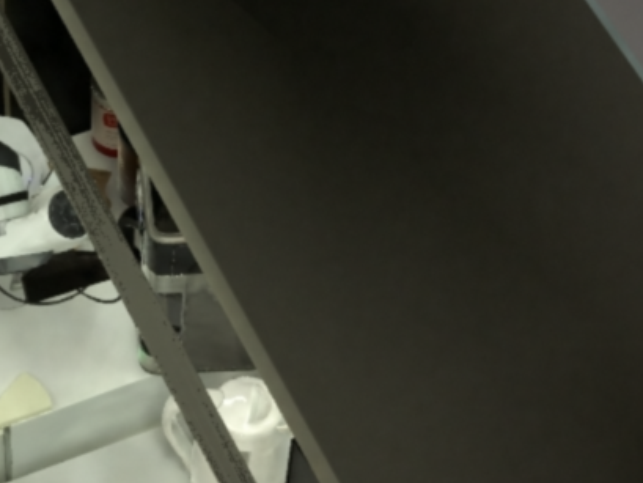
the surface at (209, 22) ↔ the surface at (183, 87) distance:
0.2 ft.
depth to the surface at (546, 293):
6.3 ft.
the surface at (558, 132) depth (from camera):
6.7 ft.
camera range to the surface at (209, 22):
6.8 ft.
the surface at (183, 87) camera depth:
6.7 ft.
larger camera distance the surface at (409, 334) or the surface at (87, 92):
The surface at (87, 92).
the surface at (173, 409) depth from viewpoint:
12.7 ft.
